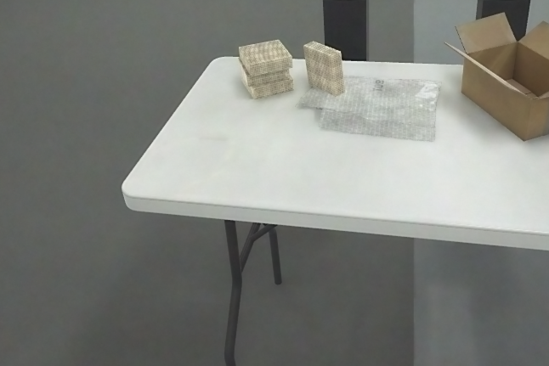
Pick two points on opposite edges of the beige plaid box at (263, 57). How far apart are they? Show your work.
Physical span ~ 11.0 cm
Edges: (243, 62), (289, 52)
Span in pixels = sqrt((289 - 243)**2 + (62 - 52)**2) = 47 px
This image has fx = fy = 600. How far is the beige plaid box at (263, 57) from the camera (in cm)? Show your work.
Distance from the camera = focal length * physical span / span in pixels = 600 * 11.0 / 47 = 140.4 cm
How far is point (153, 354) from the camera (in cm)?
172.3
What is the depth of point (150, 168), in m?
1.188
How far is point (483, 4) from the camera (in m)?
1.849
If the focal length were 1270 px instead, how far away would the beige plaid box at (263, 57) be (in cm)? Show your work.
Distance from the camera = focal length * physical span / span in pixels = 1270 * 11.0 / 47 = 297.2 cm
